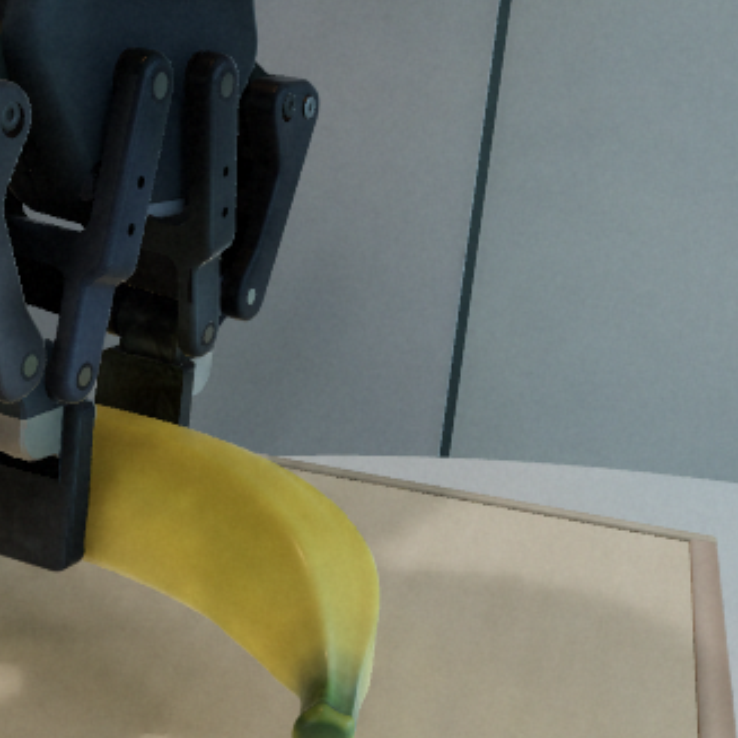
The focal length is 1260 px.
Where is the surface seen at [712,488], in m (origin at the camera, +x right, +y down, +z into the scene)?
(0.170, 0.059, 0.620)

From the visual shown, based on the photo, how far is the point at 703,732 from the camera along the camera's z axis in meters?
0.278

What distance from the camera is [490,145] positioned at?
1.226 metres

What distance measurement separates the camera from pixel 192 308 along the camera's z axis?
0.925 ft

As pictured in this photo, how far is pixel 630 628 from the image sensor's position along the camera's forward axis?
32.8 centimetres

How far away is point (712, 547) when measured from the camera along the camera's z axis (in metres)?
0.392

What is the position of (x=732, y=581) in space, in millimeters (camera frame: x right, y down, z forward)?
(148, 87, 507)

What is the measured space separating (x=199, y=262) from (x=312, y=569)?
3.07 inches

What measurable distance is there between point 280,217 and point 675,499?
34.8cm

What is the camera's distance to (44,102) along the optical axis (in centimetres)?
22.4

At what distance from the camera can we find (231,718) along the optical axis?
10.32 inches

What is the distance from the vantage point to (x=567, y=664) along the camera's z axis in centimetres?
30.4

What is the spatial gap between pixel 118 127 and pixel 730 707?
0.189m

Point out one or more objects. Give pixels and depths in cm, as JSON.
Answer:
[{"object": "yellow banana", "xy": [310, 565], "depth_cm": 23.6}]
